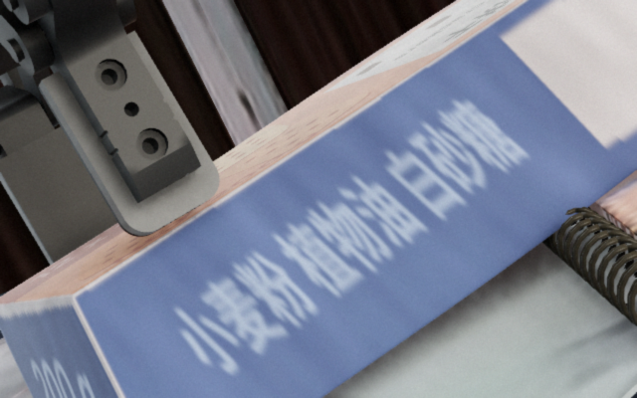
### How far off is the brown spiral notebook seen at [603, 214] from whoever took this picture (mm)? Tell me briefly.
Approximately 368mm.

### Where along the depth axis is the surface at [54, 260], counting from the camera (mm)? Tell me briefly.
Roughly 418mm.

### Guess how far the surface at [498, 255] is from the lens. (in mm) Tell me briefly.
Looks like 359mm.

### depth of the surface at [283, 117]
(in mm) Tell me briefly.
The depth is 428mm.

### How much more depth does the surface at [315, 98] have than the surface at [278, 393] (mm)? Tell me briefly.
Roughly 87mm farther from the camera.

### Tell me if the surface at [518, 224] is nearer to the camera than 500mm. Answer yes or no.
Yes

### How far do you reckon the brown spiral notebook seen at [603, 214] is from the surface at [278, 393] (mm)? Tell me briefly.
85mm

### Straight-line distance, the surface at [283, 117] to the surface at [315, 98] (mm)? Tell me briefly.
I'd say 10mm.

